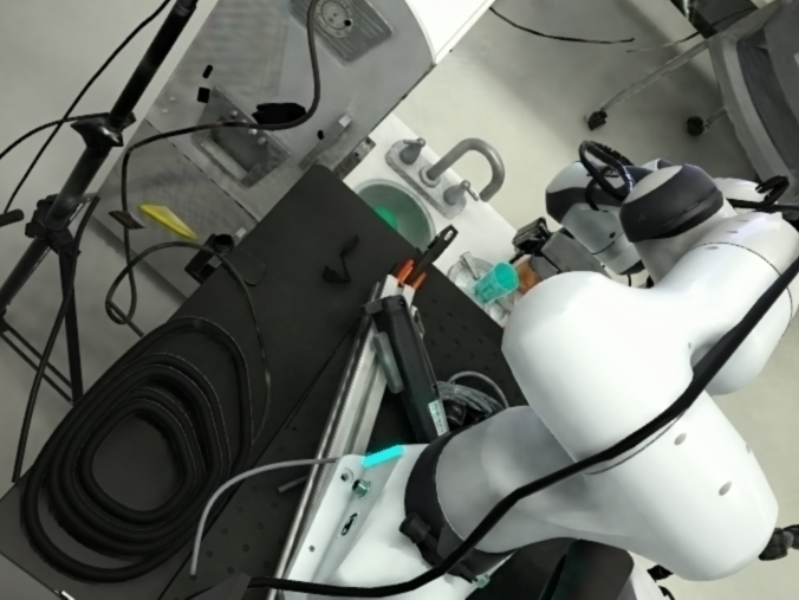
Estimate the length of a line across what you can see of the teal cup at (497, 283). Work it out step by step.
Actual span ≈ 7.7 cm
Edges: (478, 301), (513, 269)
Apparent span = √((513 − 478)² + (301 − 269)²) = 47 px
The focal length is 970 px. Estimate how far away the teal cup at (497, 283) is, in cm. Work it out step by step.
Distance = focal length × actual span / apparent span = 970 × 7.7 / 47 = 158.9 cm
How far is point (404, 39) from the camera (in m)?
1.17
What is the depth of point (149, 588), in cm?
86.4
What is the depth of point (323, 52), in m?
1.24
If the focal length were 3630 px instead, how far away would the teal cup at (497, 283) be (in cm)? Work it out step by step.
Distance = focal length × actual span / apparent span = 3630 × 7.7 / 47 = 594.7 cm
